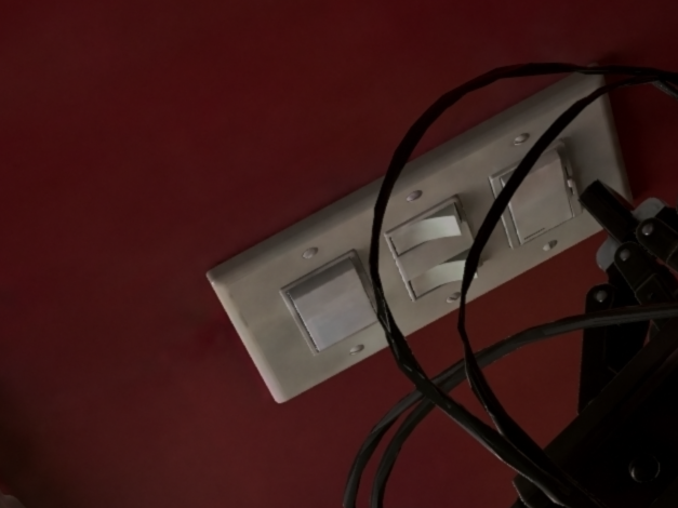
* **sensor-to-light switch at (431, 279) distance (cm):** 120.3
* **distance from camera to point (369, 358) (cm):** 125.4
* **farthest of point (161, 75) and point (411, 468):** point (411, 468)
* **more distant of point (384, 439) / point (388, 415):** point (384, 439)
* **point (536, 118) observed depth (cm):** 113.5
